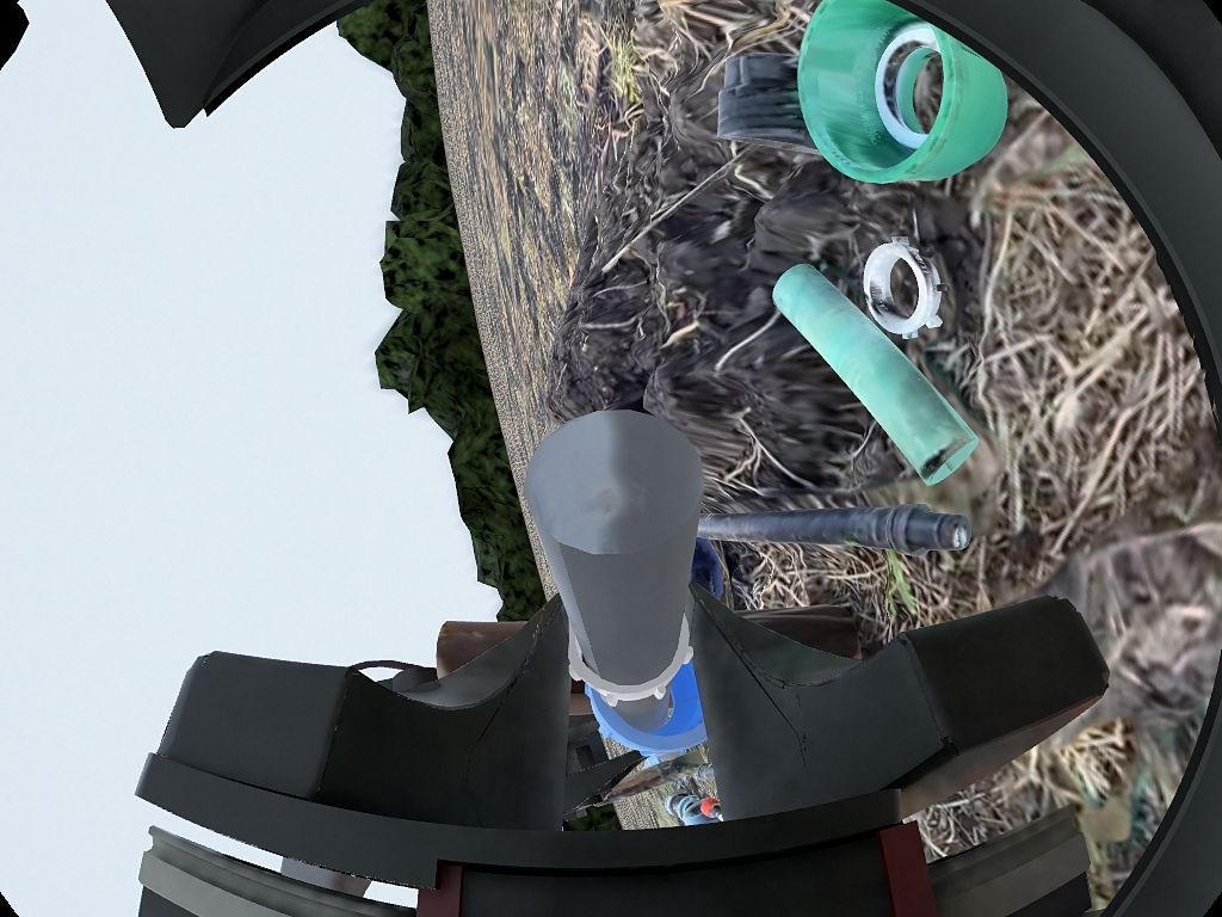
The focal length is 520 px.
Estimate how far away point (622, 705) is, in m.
0.147
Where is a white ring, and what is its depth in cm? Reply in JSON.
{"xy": [896, 57], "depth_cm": 12.0}
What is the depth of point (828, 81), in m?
0.137
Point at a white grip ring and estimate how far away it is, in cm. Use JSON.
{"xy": [635, 694], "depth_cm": 12.3}
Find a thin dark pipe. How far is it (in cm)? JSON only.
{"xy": [927, 529], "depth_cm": 16.5}
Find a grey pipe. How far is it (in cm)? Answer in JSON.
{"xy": [647, 502], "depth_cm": 10.2}
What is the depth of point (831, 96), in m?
0.140
